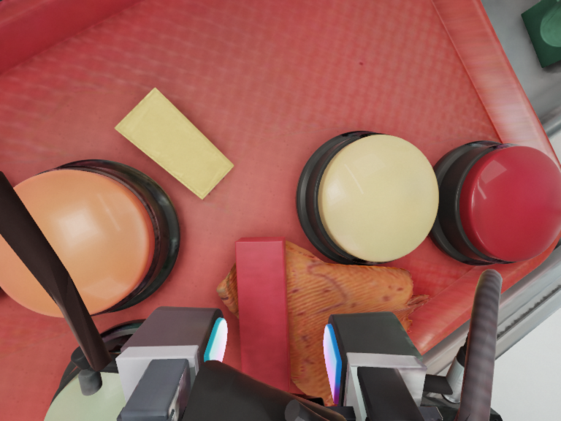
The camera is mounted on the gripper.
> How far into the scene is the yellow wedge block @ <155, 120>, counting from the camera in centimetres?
13.6
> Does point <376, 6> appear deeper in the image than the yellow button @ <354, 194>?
Yes.
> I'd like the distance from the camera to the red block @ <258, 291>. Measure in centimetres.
15.0
